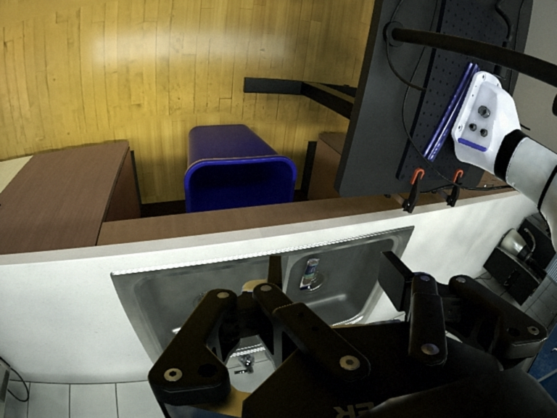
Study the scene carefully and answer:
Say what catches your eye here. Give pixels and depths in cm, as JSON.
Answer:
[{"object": "espresso machine", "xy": [7, 370], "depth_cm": 51.4}, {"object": "steel coffee carafe", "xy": [516, 250], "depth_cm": 115.9}, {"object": "granola bar", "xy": [311, 263], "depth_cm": 87.9}, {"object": "black coffee maker", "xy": [513, 281], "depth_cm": 113.8}]

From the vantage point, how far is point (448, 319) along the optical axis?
0.110 metres

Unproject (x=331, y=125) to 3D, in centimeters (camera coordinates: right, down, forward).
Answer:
(29.7, -46.3, 148.5)

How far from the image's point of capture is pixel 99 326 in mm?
580

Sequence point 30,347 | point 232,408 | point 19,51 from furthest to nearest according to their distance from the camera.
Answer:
point 19,51 → point 30,347 → point 232,408

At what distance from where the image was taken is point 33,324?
1.639 ft

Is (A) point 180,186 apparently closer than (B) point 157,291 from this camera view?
No

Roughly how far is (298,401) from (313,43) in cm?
142.2

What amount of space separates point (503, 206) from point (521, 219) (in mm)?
508

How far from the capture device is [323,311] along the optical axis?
3.347 ft

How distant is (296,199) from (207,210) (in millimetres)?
625

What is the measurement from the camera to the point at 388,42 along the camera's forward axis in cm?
38.3

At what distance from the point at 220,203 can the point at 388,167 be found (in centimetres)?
71.6

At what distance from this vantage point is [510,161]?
0.405m

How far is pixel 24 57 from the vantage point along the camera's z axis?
28.48 inches

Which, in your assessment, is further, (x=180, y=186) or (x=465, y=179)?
(x=180, y=186)

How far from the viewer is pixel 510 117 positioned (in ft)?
1.330

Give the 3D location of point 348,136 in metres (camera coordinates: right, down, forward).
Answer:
(0.133, -0.139, 0.506)
